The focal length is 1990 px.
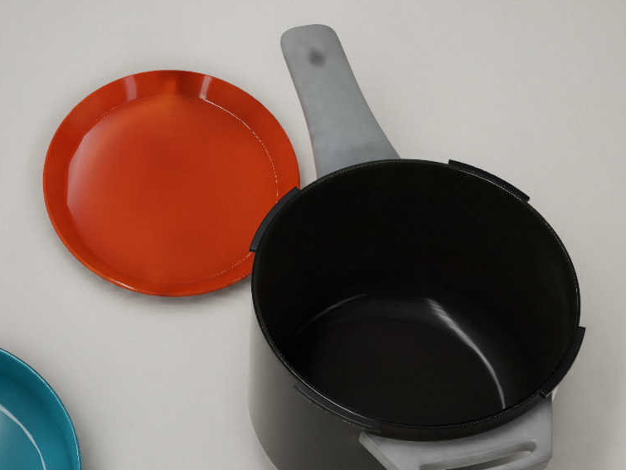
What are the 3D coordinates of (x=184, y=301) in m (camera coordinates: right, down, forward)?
(-0.049, 0.025, 0.759)

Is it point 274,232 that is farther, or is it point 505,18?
point 505,18

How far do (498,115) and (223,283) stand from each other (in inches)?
5.54

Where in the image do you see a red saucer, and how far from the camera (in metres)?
[123, 183], 0.779 metres

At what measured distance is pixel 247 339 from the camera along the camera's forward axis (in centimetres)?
75.3

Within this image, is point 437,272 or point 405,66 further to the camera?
point 405,66

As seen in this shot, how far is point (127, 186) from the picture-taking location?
779mm

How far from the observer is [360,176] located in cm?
70.4

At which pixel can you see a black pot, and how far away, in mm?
(371, 374), 744 mm

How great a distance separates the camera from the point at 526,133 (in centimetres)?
80.8

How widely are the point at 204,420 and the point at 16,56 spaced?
17.6 centimetres

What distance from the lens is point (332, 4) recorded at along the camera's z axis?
0.830m

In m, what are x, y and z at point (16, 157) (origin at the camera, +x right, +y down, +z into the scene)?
(-0.117, -0.031, 0.782)

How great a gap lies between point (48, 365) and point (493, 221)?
0.174m

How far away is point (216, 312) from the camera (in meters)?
0.758

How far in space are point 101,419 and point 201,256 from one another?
3.05 inches

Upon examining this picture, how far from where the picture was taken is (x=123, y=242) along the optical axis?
2.517ft

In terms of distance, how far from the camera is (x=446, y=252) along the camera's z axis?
740 mm

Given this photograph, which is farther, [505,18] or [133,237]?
[505,18]
